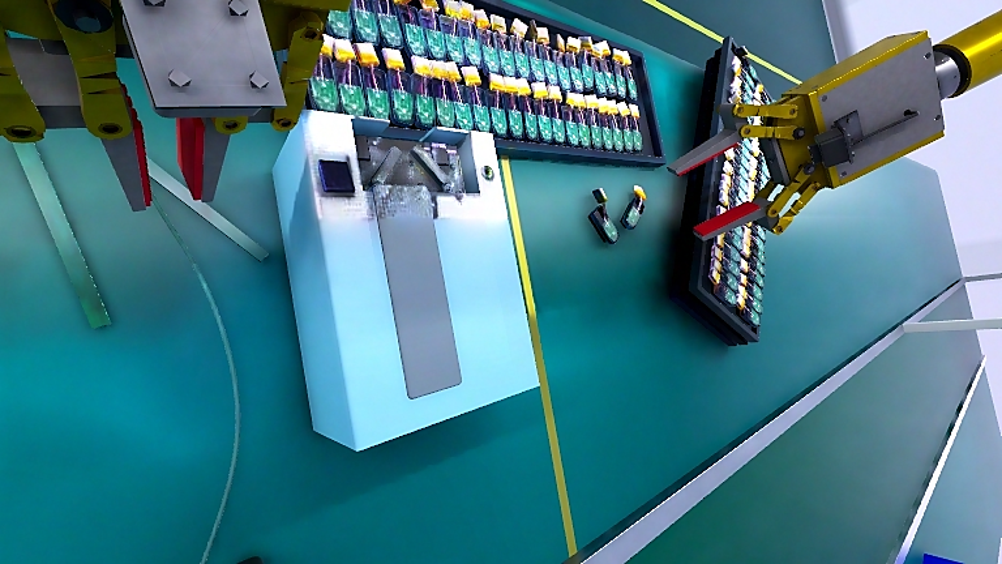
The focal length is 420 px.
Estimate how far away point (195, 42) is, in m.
0.095
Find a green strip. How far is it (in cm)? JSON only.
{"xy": [82, 281], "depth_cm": 23.0}
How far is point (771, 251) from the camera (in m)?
0.803
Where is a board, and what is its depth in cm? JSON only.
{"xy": [402, 85], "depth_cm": 34.8}
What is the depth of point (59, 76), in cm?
12.8
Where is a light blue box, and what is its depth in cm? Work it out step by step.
Pixel: (429, 259)
Edge pixels: (372, 117), (429, 425)
Apparent size = √((429 − 372)² + (425 − 117)²) = 313 px
True size ≈ 18.6 cm
Distance = focal length × true size / apparent size = 420 × 18.6 / 313 = 25.0 cm
